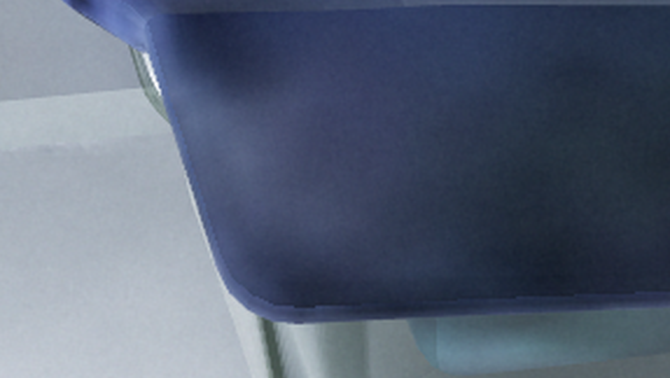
The point at x=470, y=269 and the point at x=22, y=171: which of them is farther from the lens? Reply in plain English.
=> Of the point at x=470, y=269 and the point at x=22, y=171, the more remote from the camera is the point at x=22, y=171.
Compute the depth of the point at x=143, y=183 in camera coordinates. Give it in cm. Reply in plain English.
=> Along the camera's viewing axis, the point at x=143, y=183 is 57.2 cm out.
The point at x=157, y=187 farther than the point at x=260, y=150 by (cm)? Reply in plain English.
=> The additional distance from the camera to the point at x=157, y=187, beyond the point at x=260, y=150, is 11.5 cm.
how far away is the point at x=61, y=22 from the camera in this shot
Give it in cm. Reply in plain English.
=> In this image, the depth of the point at x=61, y=22 is roughly 57.9 cm.
What is the Euclidean distance between the point at x=470, y=269 and the point at x=15, y=211 (cm)? Reply in plain English.
=> From the point at x=470, y=269 to the point at x=15, y=211 it is 12.6 cm.
What's the length of the vector from the point at x=157, y=187 to the point at x=260, y=150 (cm)? Reply in plain English.
=> The vector from the point at x=157, y=187 to the point at x=260, y=150 has a length of 11.6 cm.
Quick check: how far is the point at x=22, y=171 from the point at x=61, y=22 (cm)? Reply in plain English.
=> The vector from the point at x=22, y=171 to the point at x=61, y=22 has a length of 2.0 cm.
Say the depth of the point at x=15, y=211. Give it in cm. Reply in plain English.
=> The estimated depth of the point at x=15, y=211 from the camera is 56.6 cm.
